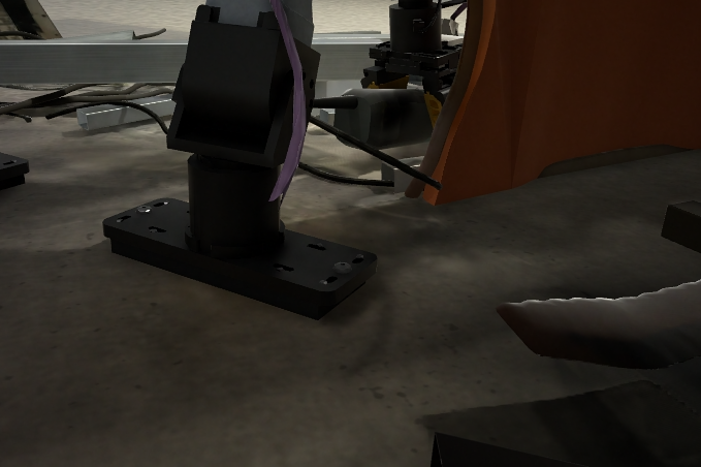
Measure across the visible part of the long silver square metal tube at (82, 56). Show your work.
Physical size ≈ 5.3 cm
Opposite edges: (82, 40), (83, 83)
Size in pixels = √((83 − 82)² + (83 − 40)²) = 43 px
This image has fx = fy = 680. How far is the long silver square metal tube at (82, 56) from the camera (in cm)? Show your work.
Depth = focal length × physical size / size in pixels = 680 × 5.3 / 43 = 83.8 cm
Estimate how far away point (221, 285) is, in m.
0.461
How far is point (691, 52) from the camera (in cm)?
76.2
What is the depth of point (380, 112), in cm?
69.5
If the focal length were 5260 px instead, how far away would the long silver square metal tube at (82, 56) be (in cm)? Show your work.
Depth = focal length × physical size / size in pixels = 5260 × 5.3 / 43 = 648.3 cm
